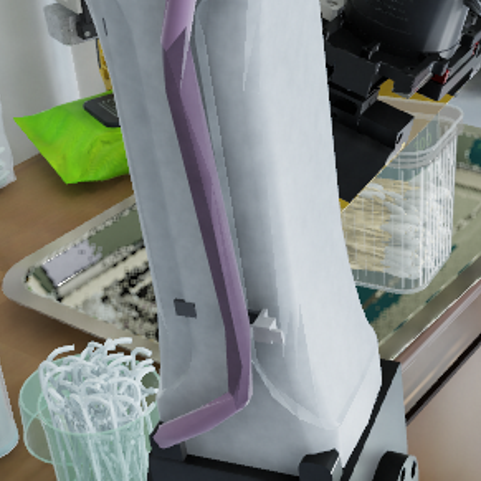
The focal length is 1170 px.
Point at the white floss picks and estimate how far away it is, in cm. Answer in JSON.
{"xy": [95, 369], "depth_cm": 54.5}
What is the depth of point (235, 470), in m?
0.362
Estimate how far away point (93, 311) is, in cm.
73.8
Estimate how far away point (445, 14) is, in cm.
53.1
